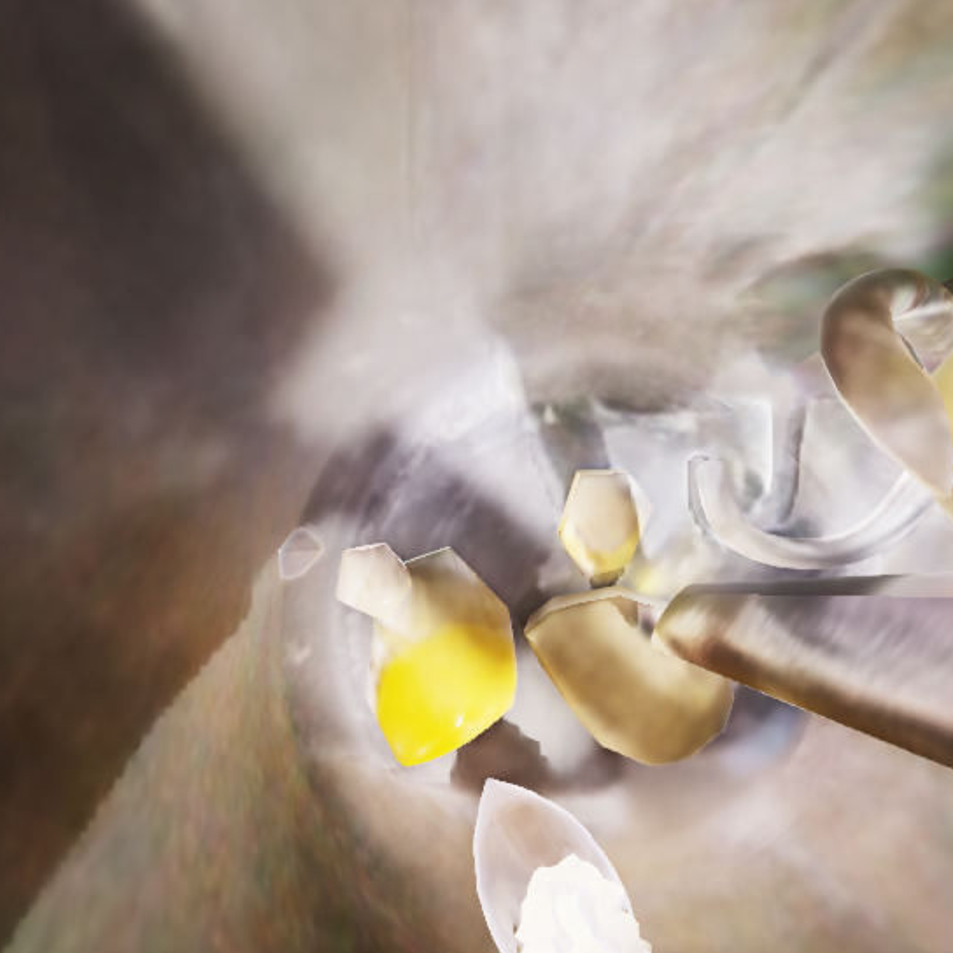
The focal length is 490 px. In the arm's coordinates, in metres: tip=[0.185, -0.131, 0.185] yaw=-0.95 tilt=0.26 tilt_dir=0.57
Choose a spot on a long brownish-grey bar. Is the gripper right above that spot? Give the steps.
Long brownish-grey bar: at (857, 647)
Spot straight below the gripper: (428, 693)
Gap right in the picture ≈ 0.136 m
Gap up in the picture ≈ 0.056 m
Picture right, in the arm's axes = (cos(yaw), sin(yaw)) = (cos(-0.95), sin(-0.95)) = (0.582, -0.813)
Picture up, in the arm's axes = (-sin(yaw), cos(yaw)) = (0.813, 0.582)
Move = gap right · picture right + gap up · picture up = 0.136 · (0.582, -0.813) + 0.056 · (0.813, 0.582) = (0.125, -0.078) m
Target = tip + move = (0.185, -0.131) + (0.125, -0.078) = (0.310, -0.209) m
Distance to move = √(0.125² + (-0.078)²) = 0.147 m
Lined up (within 0.02 m)? 0.147 ≥ 0.02, so no
